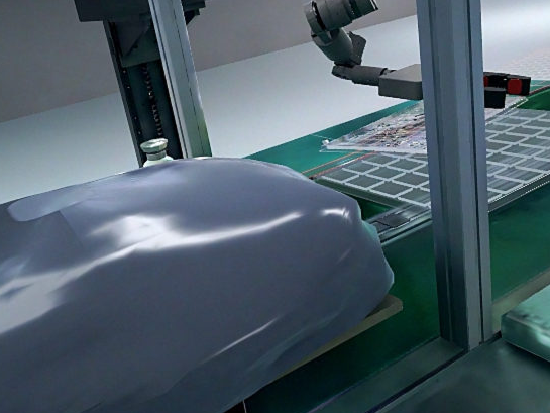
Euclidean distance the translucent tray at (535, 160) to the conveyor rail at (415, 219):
28.9cm
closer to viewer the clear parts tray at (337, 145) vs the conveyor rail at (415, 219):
the conveyor rail
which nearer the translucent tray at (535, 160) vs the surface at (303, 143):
the translucent tray at (535, 160)
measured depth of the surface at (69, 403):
39.0cm
